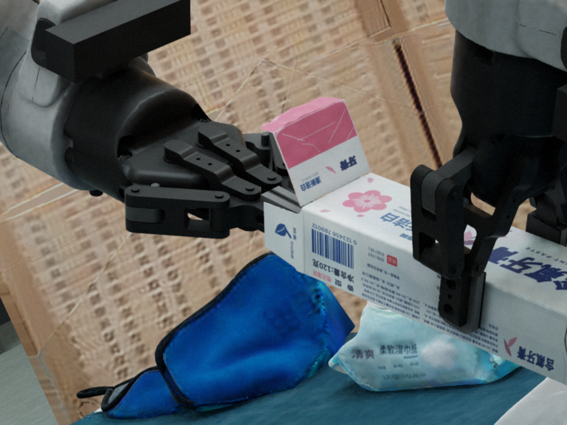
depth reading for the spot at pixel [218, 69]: 8 feet.
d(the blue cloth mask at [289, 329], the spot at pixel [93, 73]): 2 feet.
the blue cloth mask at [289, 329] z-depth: 7 feet.
